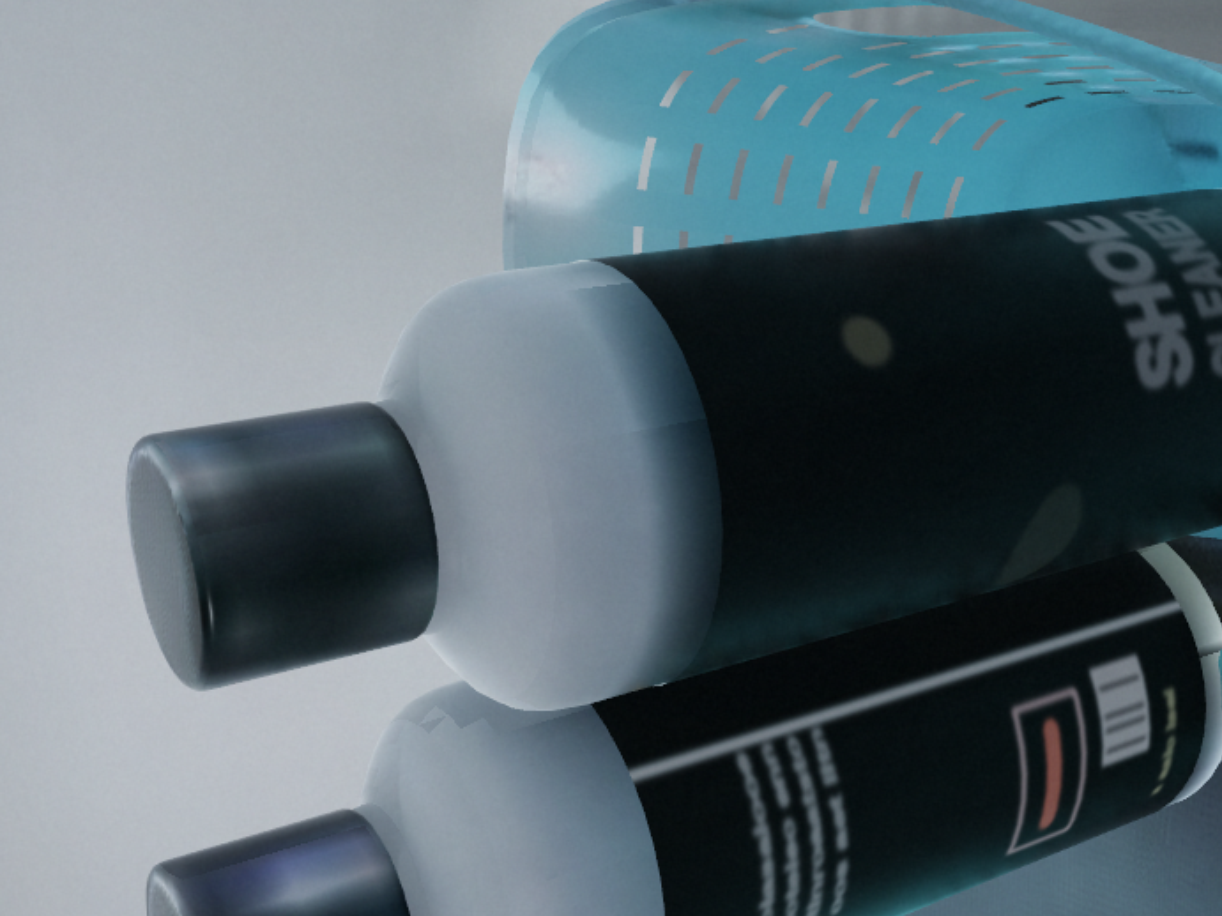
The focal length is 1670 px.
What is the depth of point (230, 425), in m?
0.172
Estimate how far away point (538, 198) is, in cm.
27.9
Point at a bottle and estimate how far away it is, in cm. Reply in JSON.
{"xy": [810, 501], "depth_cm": 18.8}
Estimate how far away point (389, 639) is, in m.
0.179
